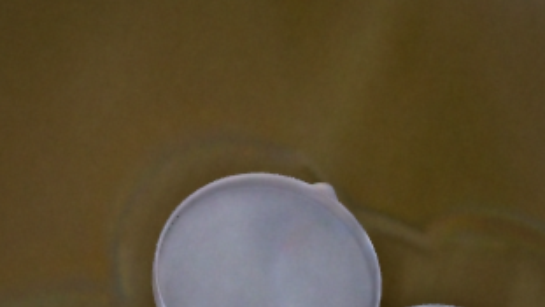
The camera is separated from the surface at 84,14 by 39.1 centimetres.
The estimated depth of the surface at 30,9 from the camera is 38.9 centimetres.
A string stretched from the surface at 367,185 to the surface at 386,51 would measure 4.2 centimetres.
The camera is separated from the surface at 246,135 by 38.1 centimetres.
In this image, the depth of the surface at 386,51 is roughly 40.3 centimetres.
The distance of the surface at 134,6 from the surface at 30,9 is about 2.7 centimetres.
